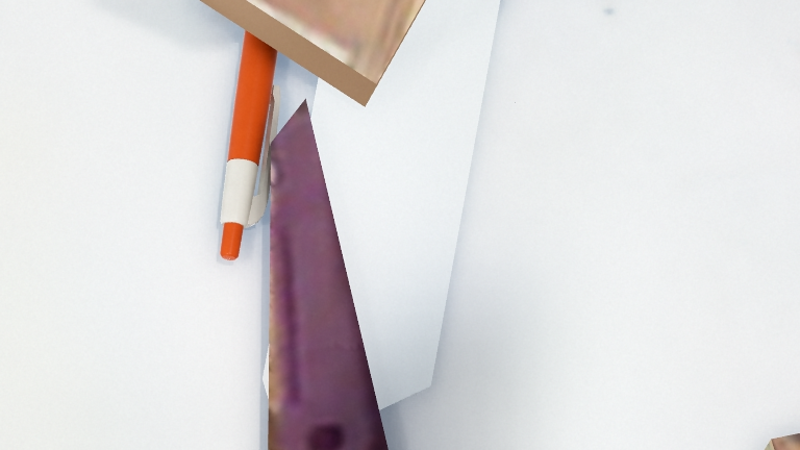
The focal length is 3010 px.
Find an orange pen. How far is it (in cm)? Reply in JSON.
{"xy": [240, 201], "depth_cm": 86.1}
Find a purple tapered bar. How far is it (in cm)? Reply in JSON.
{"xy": [310, 392], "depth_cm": 84.2}
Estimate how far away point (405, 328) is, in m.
0.860
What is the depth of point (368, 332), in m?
0.859
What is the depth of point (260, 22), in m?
0.866
